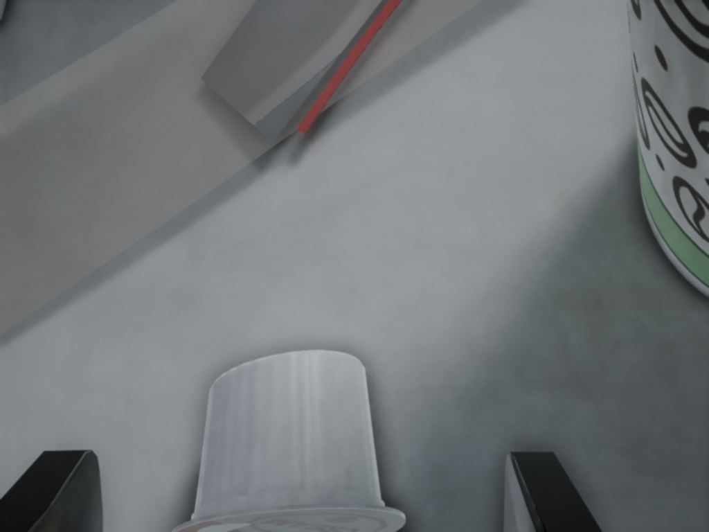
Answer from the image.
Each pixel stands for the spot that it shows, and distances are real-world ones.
The straight-line distance between point <571, 113> and point <615, 508> is 0.071 m.
A straight line from point <554, 187> to point <352, 188> would be 0.039 m long.
In this image, the depth of point <473, 335> is roughly 0.148 m.
Of point <352, 188> and point <644, 499>, the camera is farther from point <352, 188>.
Going straight from point <548, 330> to point <473, 335> covers 0.013 m.
The depth at point <615, 508> is 0.135 m.
From where the picture was taken, point <554, 187> is about 0.152 m away.
